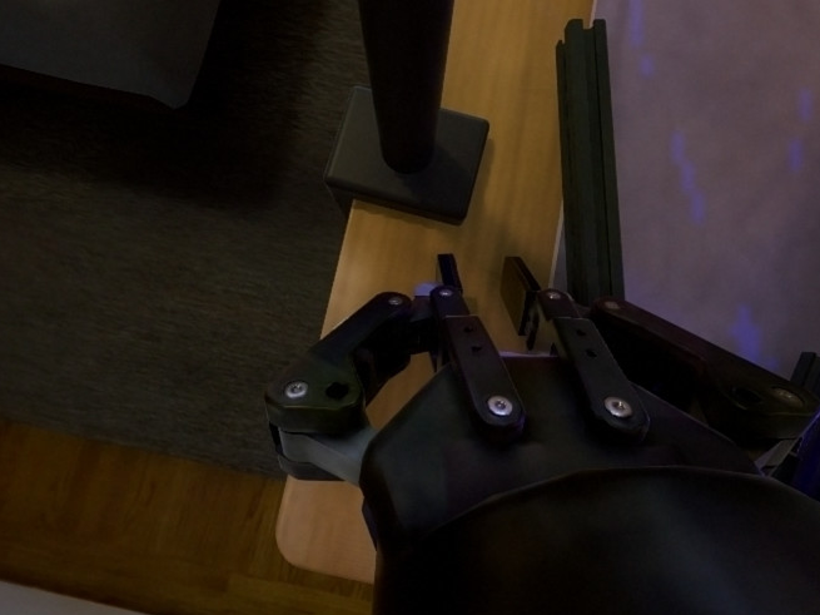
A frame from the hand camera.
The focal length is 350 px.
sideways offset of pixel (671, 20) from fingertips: 0.123 metres right
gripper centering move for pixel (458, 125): 0.006 metres left; 0.065 metres up
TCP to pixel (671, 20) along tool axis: 0.100 metres
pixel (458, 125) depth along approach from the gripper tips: 0.053 metres
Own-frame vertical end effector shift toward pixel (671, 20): up
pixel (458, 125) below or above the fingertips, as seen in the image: above
